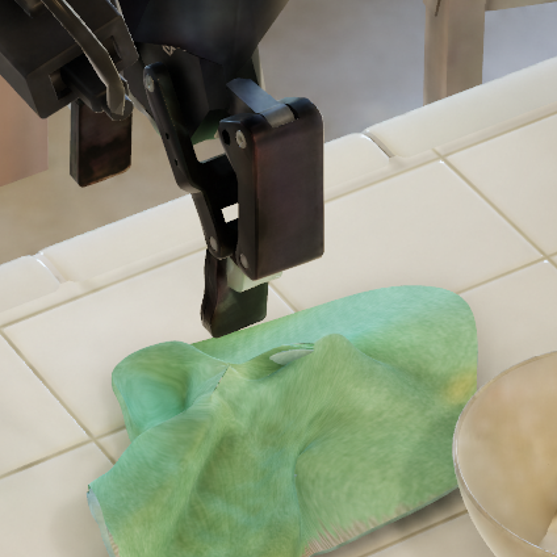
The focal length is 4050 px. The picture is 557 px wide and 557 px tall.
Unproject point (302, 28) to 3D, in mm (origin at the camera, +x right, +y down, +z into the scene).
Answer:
(20, -208, 3365)

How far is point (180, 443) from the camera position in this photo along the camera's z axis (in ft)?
5.146

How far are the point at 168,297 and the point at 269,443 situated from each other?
0.383 feet

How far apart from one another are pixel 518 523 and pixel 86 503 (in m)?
0.170

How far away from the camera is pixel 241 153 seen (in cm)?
130.3

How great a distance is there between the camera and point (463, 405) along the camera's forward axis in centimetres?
163.0

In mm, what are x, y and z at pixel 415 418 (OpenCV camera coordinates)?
(55, 56, 1619)

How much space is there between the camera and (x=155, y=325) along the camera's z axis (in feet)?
5.511

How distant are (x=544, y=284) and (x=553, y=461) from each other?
5.34 inches

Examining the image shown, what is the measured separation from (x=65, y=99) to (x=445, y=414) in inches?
17.05

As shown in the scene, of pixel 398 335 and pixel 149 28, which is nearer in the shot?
pixel 149 28

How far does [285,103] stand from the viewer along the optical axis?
51.50 inches

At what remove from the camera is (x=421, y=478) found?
1.600 meters

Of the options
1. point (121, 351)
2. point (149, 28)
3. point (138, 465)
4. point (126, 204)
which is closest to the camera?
point (149, 28)

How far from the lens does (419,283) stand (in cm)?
170.4

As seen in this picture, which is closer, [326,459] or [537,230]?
[326,459]

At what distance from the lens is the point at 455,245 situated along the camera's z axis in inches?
67.87
